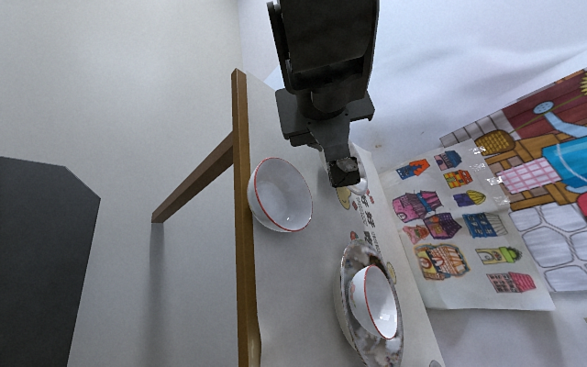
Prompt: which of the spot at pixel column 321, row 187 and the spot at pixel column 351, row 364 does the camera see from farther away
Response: spot at pixel column 321, row 187

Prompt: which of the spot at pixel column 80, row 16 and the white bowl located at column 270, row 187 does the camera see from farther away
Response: spot at pixel column 80, row 16

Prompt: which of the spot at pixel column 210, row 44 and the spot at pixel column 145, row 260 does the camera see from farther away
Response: spot at pixel column 210, row 44

